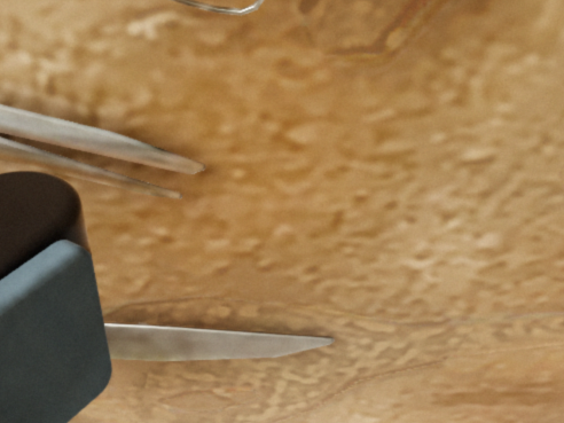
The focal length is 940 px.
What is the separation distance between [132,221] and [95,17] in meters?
0.05

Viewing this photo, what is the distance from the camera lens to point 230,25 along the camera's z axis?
164mm

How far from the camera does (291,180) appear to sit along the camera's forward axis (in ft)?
0.63

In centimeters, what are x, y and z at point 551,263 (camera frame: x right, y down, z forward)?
(6.0, 1.2, 21.1)

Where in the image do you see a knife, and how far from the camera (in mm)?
[151,341], 231 mm

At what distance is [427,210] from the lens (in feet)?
0.65

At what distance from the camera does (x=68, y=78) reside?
174 millimetres

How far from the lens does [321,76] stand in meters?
0.17

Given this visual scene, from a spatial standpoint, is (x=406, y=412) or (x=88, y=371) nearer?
(x=88, y=371)

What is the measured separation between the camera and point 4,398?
0.10 meters

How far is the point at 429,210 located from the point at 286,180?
3.1 centimetres

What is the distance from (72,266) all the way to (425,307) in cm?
14.0

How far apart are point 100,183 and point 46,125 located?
22 mm

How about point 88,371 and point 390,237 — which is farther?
point 390,237

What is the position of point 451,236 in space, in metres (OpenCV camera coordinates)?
(0.037, 0.006, 0.205)

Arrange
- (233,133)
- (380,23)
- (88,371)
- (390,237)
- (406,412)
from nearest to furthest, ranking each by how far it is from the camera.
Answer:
(88,371) → (380,23) → (233,133) → (390,237) → (406,412)

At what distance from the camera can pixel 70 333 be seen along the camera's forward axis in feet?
0.33

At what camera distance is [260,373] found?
251 millimetres
